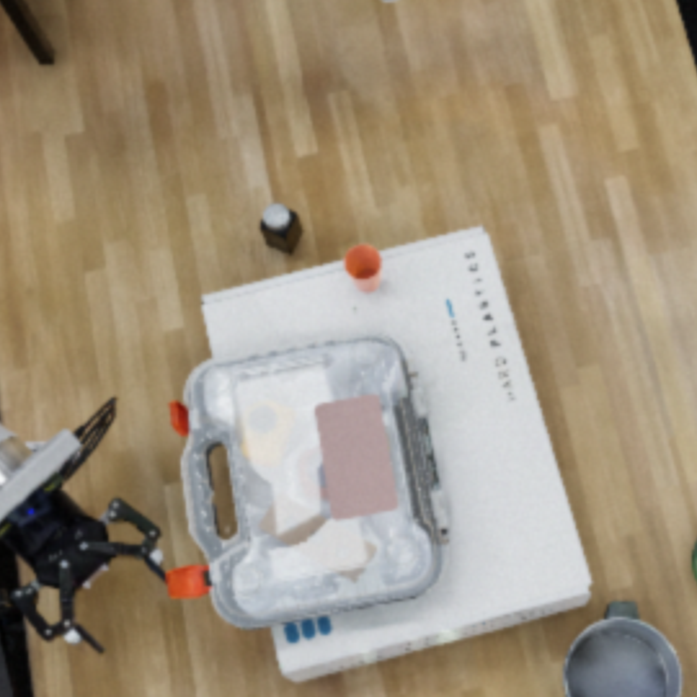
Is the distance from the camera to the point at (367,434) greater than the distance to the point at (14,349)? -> Nope
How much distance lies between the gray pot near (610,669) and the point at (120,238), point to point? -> 0.78 m
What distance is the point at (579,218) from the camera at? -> 1.49 m
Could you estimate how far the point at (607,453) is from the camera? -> 1.39 m
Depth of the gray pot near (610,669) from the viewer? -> 1.31 m
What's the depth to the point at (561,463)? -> 1.39 m
